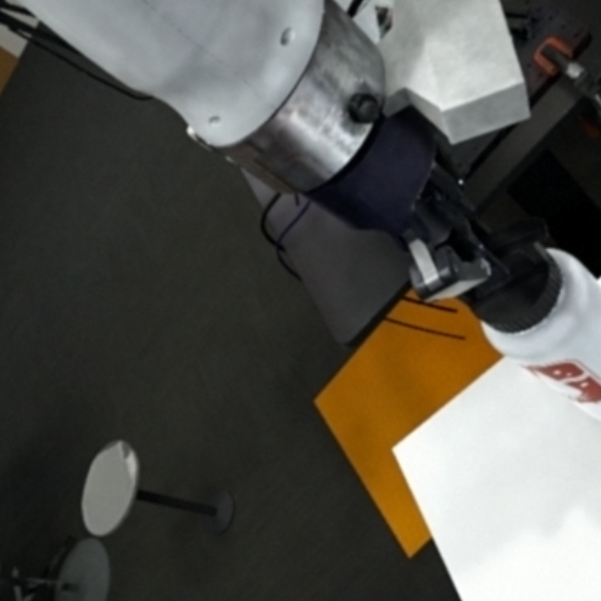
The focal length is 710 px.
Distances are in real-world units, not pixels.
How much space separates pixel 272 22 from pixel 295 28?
1.1cm

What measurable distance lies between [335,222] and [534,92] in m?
0.310

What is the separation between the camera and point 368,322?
896mm

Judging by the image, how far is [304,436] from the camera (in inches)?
81.99

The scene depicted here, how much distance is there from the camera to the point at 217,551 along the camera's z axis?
2159mm

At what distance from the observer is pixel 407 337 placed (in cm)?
194.2

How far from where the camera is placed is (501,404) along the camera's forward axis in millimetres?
803

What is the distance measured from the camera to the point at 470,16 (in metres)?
0.343

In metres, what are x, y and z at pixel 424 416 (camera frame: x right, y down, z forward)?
(0.328, 0.307, 1.788)

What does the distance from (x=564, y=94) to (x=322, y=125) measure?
0.562m

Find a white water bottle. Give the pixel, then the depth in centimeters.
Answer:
(560,354), 52.8 centimeters

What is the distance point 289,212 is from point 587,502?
2.031 feet

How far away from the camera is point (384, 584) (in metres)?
1.663

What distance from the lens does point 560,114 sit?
2.640 ft

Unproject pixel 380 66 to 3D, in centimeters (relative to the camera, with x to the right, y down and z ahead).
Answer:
(4.1, -10.7, 36.5)
